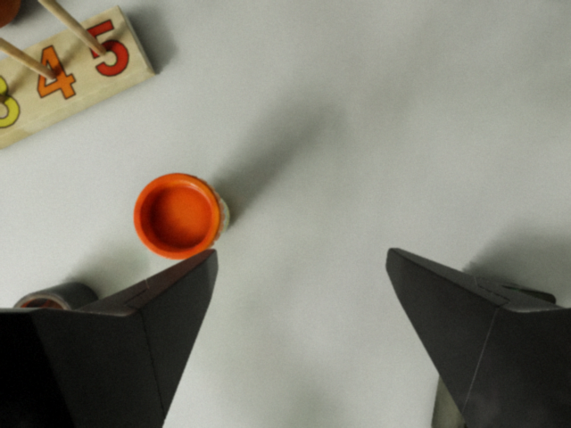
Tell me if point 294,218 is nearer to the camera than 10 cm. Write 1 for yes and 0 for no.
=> 0
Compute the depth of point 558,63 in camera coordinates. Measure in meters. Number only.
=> 0.20
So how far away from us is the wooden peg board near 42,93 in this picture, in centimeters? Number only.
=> 19
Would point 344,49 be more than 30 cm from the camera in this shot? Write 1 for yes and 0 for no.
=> 0
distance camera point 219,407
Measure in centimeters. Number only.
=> 20
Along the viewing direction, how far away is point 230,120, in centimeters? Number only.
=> 20
